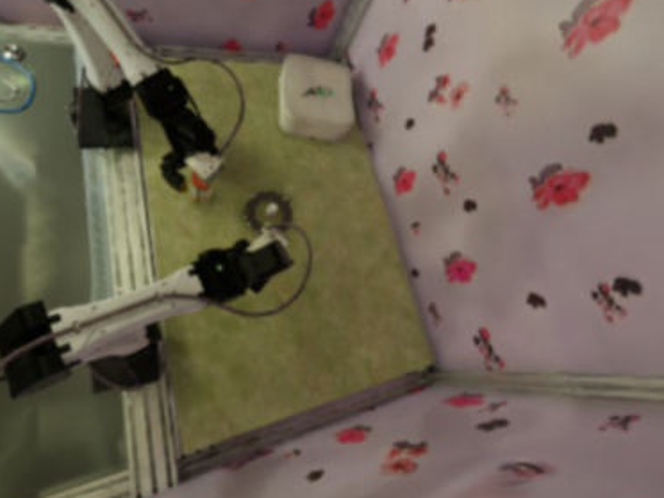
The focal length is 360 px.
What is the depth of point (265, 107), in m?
1.174
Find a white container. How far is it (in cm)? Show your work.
Location: (331, 109)
Edges: (316, 58), (316, 139)
Size in the image = 139 − 58 = 81 px
Actual size ≈ 27.8 cm
Distance from the camera = focal length × actual size ÷ size in the image = 360 × 27.8 ÷ 81 = 123.6 cm
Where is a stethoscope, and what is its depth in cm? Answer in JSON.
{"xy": [8, 50], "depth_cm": 92.5}
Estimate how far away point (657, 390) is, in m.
0.559
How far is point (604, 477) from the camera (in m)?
0.414
